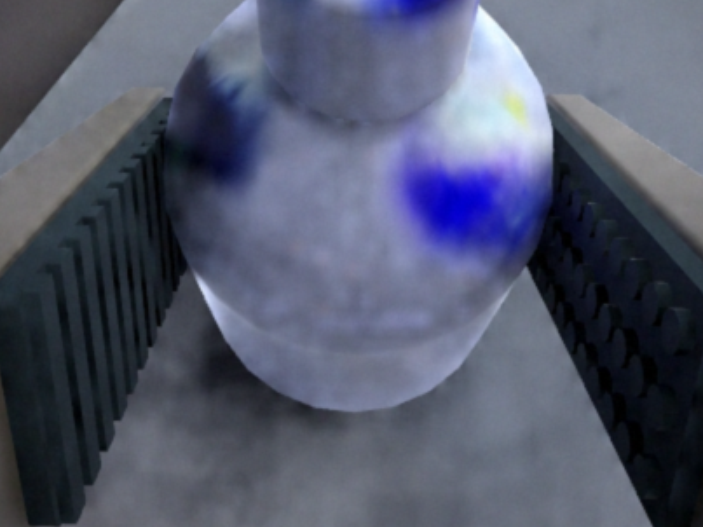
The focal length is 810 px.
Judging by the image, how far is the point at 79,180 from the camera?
6.7 centimetres

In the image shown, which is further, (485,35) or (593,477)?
(593,477)

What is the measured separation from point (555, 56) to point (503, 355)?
61 mm

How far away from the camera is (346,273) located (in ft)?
0.240

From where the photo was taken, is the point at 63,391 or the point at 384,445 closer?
the point at 63,391

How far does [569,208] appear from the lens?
0.269 ft

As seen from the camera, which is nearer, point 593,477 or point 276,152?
point 276,152

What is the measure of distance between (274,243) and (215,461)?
0.225 ft

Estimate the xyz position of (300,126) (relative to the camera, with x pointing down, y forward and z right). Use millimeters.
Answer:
(-11, 68, -4)

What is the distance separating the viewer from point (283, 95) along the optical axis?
0.222 ft

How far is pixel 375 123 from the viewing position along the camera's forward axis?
66mm

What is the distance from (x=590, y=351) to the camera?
2.85 inches

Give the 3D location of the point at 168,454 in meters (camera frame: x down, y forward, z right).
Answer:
(0.031, 0.131, -0.030)

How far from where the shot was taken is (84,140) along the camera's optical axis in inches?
3.04

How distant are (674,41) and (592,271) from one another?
0.344 feet

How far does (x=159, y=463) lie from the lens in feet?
0.428

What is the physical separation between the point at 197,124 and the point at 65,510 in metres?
0.036
